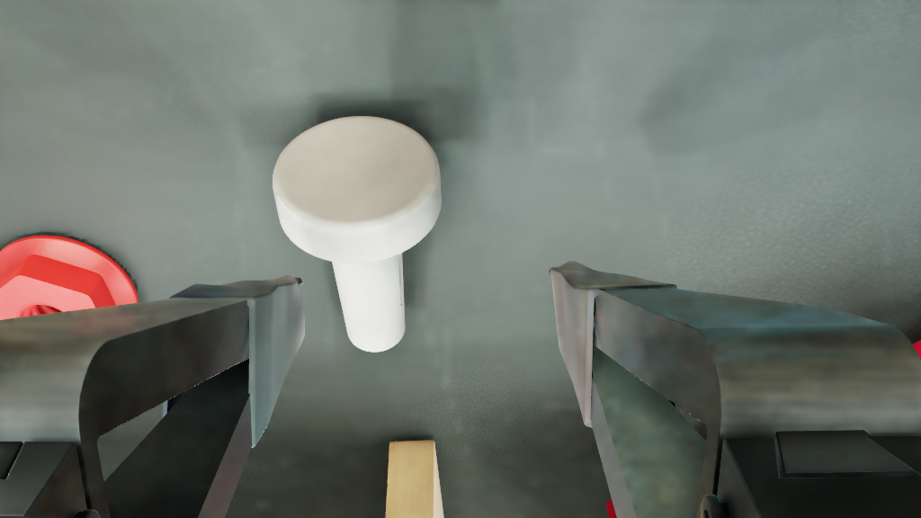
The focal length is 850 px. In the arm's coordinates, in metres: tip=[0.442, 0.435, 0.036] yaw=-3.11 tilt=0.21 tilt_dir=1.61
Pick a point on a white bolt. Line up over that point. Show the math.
White bolt: at (377, 168)
Going straight down, the gripper lands at: (431, 172)
Gap right in the picture ≈ -0.011 m
Gap up in the picture ≈ 0.012 m
Picture right, in the arm's axes = (cos(yaw), sin(yaw)) = (cos(-3.11), sin(-3.11)) = (-1.000, -0.032)
Picture up, in the arm's axes = (-sin(yaw), cos(yaw)) = (0.032, -1.000)
Move = gap right × picture right + gap up × picture up = -0.011 × (-1.000, -0.032) + 0.012 × (0.032, -1.000) = (0.011, -0.012) m
Goal = tip + move = (0.442, 0.435) + (0.011, -0.012) = (0.453, 0.423) m
Length of the move = √(0.011² + (-0.012)²) = 0.016 m
Lined up already (within 0.02 m)? 0.016 < 0.02, so yes
